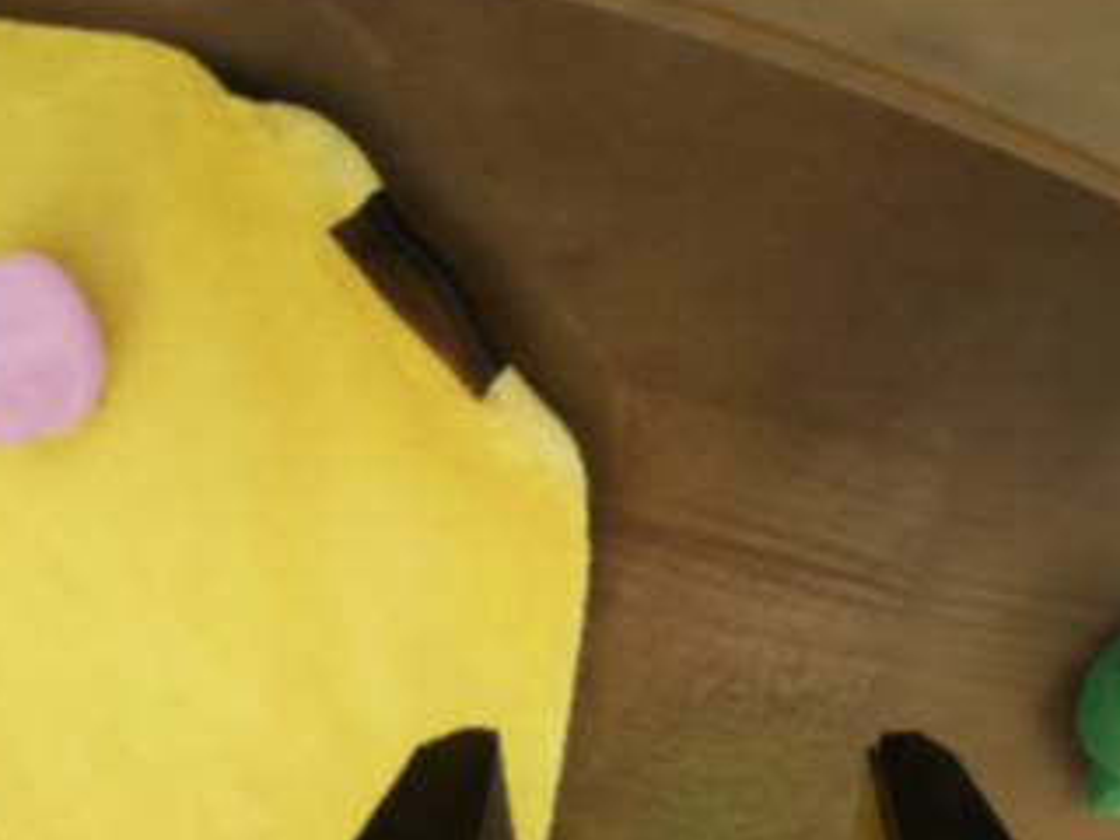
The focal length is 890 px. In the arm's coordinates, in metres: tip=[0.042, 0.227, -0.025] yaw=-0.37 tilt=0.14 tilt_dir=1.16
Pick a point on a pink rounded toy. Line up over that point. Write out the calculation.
Pink rounded toy: at (5, 320)
Spot straight below the gripper: (677, 546)
Gap right in the image ≈ -0.132 m
Gap up in the image ≈ 0.060 m
Image right, in the arm's axes = (cos(yaw), sin(yaw)) = (cos(-0.37), sin(-0.37)) = (0.932, -0.362)
Image up, in the arm's axes = (-sin(yaw), cos(yaw)) = (0.362, 0.932)
Move = gap right × image right + gap up × image up = -0.132 × (0.932, -0.362) + 0.060 × (0.362, 0.932) = (-0.101, 0.104) m
Target = tip + move = (0.042, 0.227) + (-0.101, 0.104) = (-0.059, 0.331) m
Length of the move = √((-0.101)² + 0.104²) = 0.145 m
Already lined up (within 0.02 m)? 0.145 ≥ 0.02, so no
